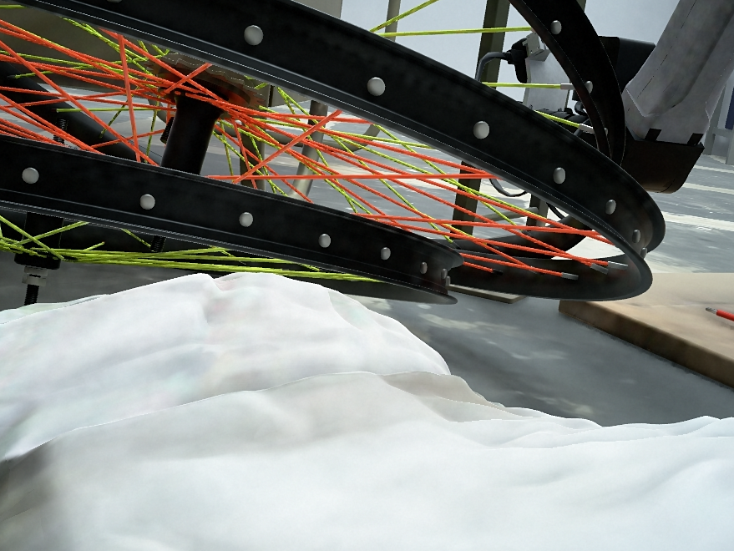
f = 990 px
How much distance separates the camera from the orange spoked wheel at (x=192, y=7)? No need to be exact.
It's roughly 0.34 m from the lens.

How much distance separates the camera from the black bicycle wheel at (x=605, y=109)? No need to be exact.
It's roughly 0.57 m from the lens.

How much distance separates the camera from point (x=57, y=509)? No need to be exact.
It's roughly 0.29 m from the lens.

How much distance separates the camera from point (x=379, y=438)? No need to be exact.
It's roughly 0.32 m from the lens.

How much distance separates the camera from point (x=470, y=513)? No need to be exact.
It's roughly 0.28 m from the lens.

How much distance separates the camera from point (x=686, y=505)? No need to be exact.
It's roughly 0.27 m from the lens.

